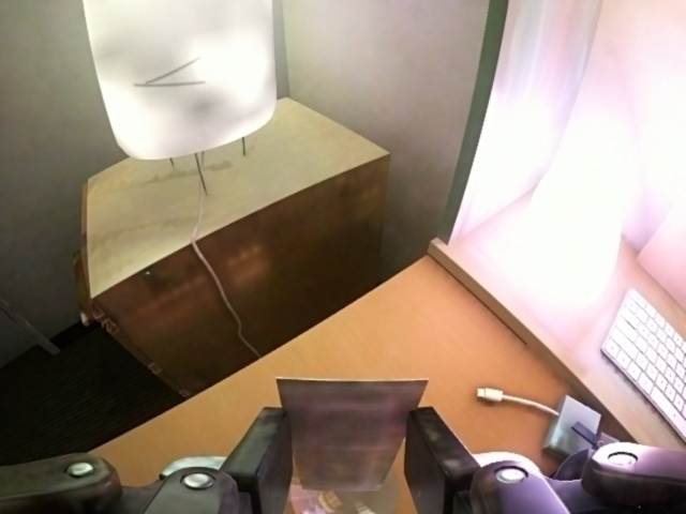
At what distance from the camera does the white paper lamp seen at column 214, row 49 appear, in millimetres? 297
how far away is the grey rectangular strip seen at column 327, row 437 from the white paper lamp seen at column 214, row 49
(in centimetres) 39
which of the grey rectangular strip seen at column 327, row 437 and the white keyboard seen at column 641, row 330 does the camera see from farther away white keyboard
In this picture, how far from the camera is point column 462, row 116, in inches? 21
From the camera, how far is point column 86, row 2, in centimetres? 21
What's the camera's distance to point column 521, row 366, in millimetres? 260
